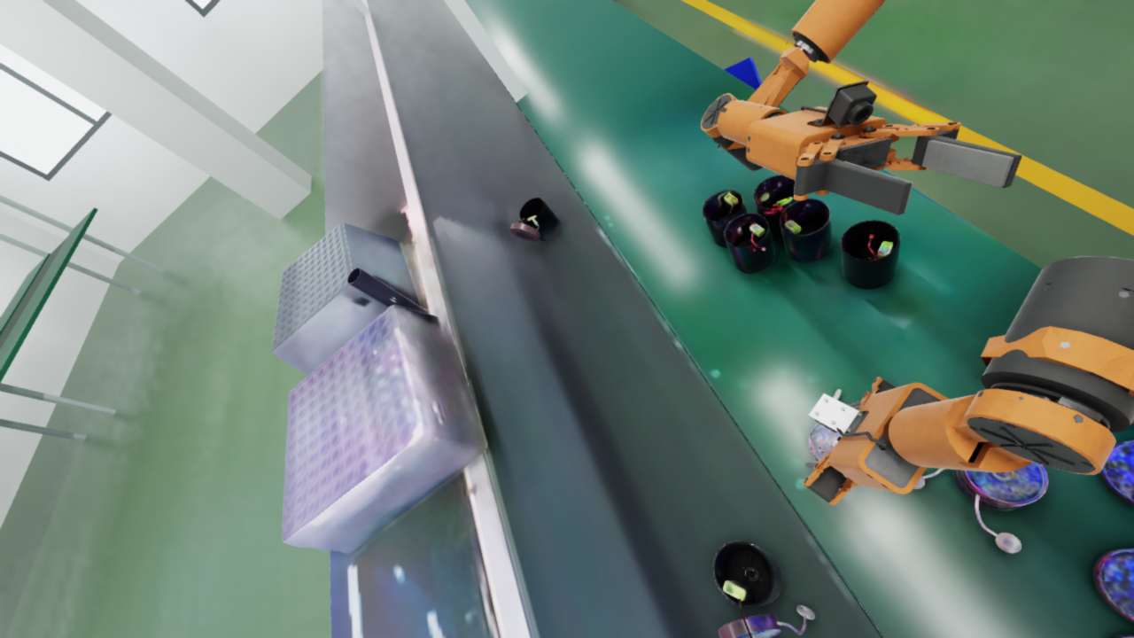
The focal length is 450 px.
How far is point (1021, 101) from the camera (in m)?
1.392
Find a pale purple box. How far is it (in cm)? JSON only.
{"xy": [400, 394], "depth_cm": 78.2}
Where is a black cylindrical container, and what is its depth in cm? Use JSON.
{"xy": [875, 269], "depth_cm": 56.3}
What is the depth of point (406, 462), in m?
0.741
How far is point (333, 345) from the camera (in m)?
1.080
